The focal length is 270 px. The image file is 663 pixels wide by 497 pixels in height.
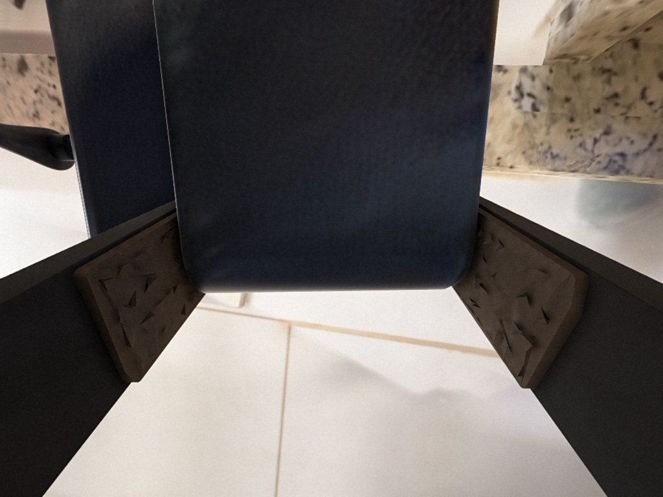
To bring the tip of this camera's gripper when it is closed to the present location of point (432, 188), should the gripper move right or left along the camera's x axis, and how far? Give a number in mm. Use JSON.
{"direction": "right", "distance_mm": 22}

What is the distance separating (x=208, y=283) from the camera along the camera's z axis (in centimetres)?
6.5

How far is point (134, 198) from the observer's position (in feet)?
0.307

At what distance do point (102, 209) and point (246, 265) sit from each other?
0.071 m

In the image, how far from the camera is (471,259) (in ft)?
0.209

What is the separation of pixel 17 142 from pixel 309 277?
5.79 inches

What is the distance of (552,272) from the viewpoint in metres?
0.042

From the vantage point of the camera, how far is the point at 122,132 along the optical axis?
0.089m

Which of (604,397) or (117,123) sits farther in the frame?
(117,123)

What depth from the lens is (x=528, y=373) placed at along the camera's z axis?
48 millimetres

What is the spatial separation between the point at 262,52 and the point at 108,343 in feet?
0.198

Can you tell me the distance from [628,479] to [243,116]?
0.267ft

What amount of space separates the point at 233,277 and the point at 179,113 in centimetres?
3.7

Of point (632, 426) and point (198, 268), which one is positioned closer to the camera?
point (632, 426)

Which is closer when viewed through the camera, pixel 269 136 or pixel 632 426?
pixel 632 426

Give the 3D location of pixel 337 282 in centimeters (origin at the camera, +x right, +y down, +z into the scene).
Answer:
(0.2, 0.8, 6.6)

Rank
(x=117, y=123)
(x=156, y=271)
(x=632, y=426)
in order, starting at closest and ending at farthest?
(x=632, y=426) < (x=156, y=271) < (x=117, y=123)

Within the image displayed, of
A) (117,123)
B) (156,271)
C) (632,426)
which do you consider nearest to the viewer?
(632,426)

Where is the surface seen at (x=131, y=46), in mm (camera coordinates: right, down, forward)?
(-64, -64, 85)

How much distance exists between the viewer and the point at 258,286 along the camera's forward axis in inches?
2.62

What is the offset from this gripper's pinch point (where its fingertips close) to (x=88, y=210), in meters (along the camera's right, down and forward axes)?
(-0.086, -0.009, 0.010)

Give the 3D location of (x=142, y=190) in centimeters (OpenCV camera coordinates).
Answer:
(-6.6, -2.0, 9.3)

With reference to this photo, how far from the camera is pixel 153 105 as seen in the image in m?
0.088

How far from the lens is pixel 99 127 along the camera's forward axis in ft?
0.292

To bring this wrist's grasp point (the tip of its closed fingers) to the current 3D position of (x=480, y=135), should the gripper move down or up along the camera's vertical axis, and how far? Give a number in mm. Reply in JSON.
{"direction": "up", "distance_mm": 20}

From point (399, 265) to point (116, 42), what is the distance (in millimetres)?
111

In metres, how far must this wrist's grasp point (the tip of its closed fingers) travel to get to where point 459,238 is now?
0.037
